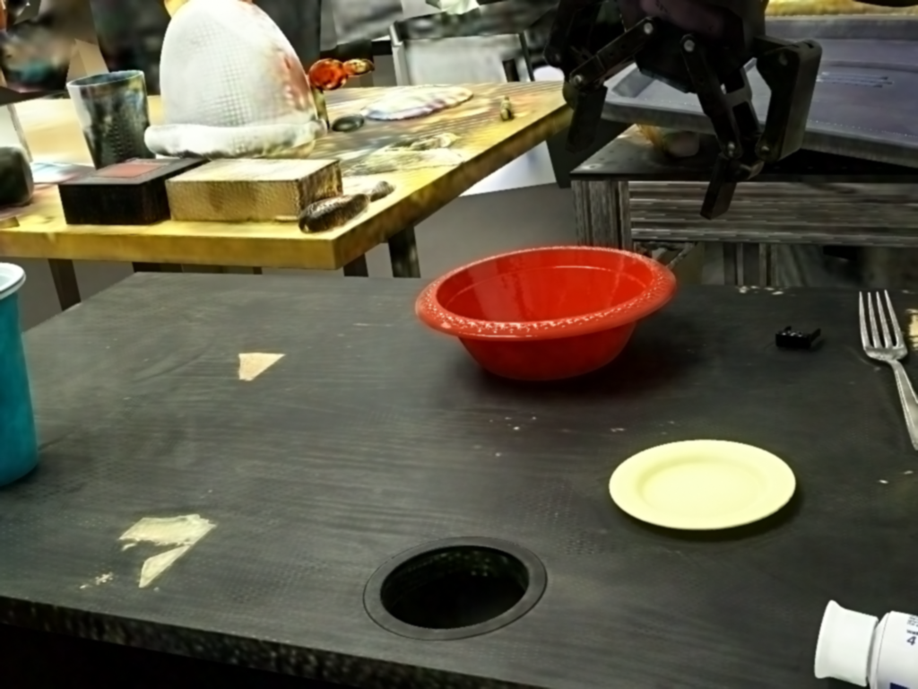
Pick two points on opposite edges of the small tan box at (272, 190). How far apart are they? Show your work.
True size ≈ 18.1 cm
Edge pixels: (165, 189), (343, 191)
Size in pixels = √((343 − 165)² + (191 − 189)²) = 178 px
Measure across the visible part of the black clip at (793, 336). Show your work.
True size ≈ 2.5 cm
Edge pixels: (775, 335), (814, 339)
Size in pixels = √((814 − 775)² + (339 − 335)²) = 39 px
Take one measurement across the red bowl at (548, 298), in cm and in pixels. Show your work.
True size ≈ 15.5 cm
Edge pixels: (424, 323), (664, 304)
Size in pixels = √((664 − 424)² + (323 − 304)²) = 241 px
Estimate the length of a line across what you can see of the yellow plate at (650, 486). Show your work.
True size ≈ 9.5 cm
Edge pixels: (609, 485), (795, 485)
Size in pixels = 795 − 609 = 186 px
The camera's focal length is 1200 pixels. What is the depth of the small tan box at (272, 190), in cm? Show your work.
Depth = focal length × true size ÷ size in pixels = 1200 × 18.1 ÷ 178 = 122.0 cm
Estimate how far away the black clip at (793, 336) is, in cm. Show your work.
Depth = focal length × true size ÷ size in pixels = 1200 × 2.5 ÷ 39 = 76.9 cm
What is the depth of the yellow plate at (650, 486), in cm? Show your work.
Depth = focal length × true size ÷ size in pixels = 1200 × 9.5 ÷ 186 = 61.3 cm
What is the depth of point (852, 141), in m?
0.84
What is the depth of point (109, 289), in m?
1.11
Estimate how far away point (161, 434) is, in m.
0.79
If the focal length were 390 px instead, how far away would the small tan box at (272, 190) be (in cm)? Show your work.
Depth = focal length × true size ÷ size in pixels = 390 × 18.1 ÷ 178 = 39.7 cm
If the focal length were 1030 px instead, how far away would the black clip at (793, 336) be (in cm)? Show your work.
Depth = focal length × true size ÷ size in pixels = 1030 × 2.5 ÷ 39 = 66.0 cm
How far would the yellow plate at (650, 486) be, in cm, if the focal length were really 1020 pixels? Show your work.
Depth = focal length × true size ÷ size in pixels = 1020 × 9.5 ÷ 186 = 52.1 cm
